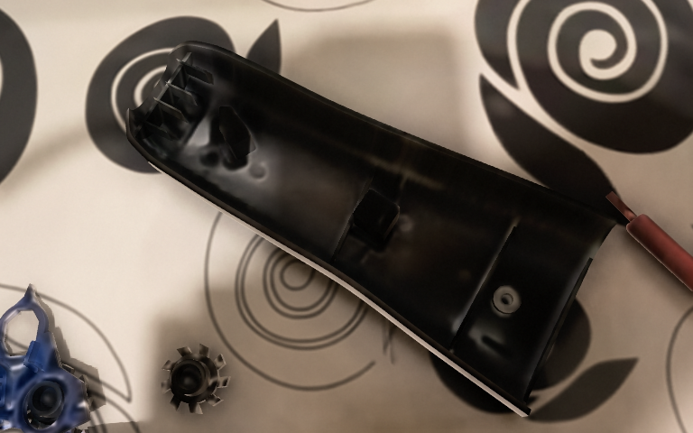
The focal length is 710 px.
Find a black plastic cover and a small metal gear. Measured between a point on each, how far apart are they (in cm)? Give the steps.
Black plastic cover: pixel (486, 267), depth ≈ 19.3 cm
Small metal gear: pixel (193, 385), depth ≈ 18.3 cm
Gap in the image plane ≈ 8.3 cm
Depth gap = 19.3 − 18.3 = 1.0 cm
Straight-line distance = √(gap in the image plane² + depth gap²) = √(8.3² + 1.0²) = 8.4 cm
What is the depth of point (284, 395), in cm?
18.7
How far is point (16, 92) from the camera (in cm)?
21.6
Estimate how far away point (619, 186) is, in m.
0.202
